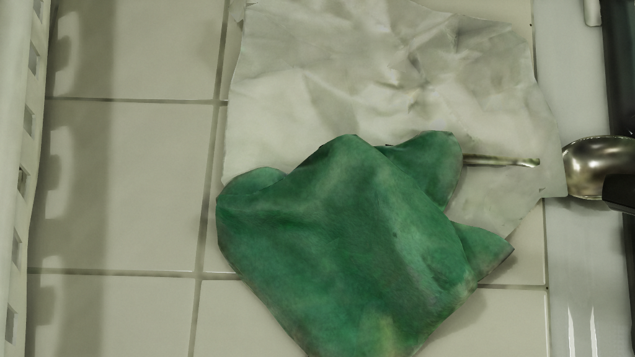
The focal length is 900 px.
lens-to-green cloth seen at column 365, row 266 distance: 19 inches.
distance the green cloth seen at column 365, row 266 to the spot at column 57, row 310: 7 inches.
3D dist the spot at column 298, row 12 to the spot at column 258, row 142: 3 inches.
est. distance the spot at column 134, row 126 to the spot at column 392, row 9: 7 inches.
the spot at column 392, row 9 depth estimate: 22 inches.
viewer distance to the spot at column 319, row 131: 21 inches.
